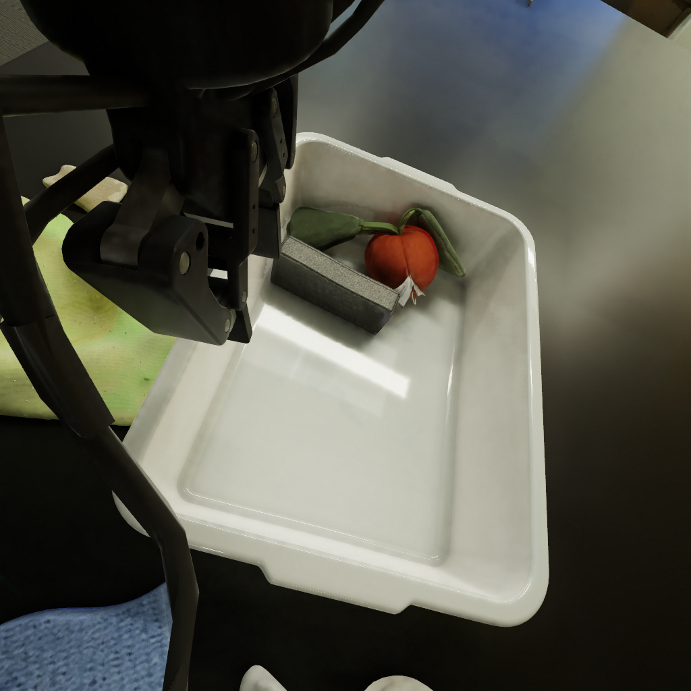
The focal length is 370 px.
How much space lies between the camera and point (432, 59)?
2.357 ft

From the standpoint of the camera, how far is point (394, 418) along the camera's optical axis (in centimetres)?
35.6

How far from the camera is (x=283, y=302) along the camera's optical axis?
37.7 cm

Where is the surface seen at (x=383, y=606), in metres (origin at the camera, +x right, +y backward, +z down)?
(0.021, -0.198, 0.140)

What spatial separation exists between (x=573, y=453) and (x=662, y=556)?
126mm

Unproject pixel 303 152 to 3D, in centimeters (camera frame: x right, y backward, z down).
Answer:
(-4.1, -35.7, -18.7)

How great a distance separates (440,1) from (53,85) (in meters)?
1.137

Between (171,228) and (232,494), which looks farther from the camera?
(232,494)

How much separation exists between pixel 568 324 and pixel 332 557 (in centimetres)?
44.5

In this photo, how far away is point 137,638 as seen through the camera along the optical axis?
22.3cm

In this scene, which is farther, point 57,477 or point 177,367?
point 57,477

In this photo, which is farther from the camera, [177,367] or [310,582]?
[177,367]

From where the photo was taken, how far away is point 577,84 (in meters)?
0.869

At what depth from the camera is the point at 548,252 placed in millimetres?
548

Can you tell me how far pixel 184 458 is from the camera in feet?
0.913

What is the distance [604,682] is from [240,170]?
461 mm

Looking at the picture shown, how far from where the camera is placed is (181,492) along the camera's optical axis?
0.904ft
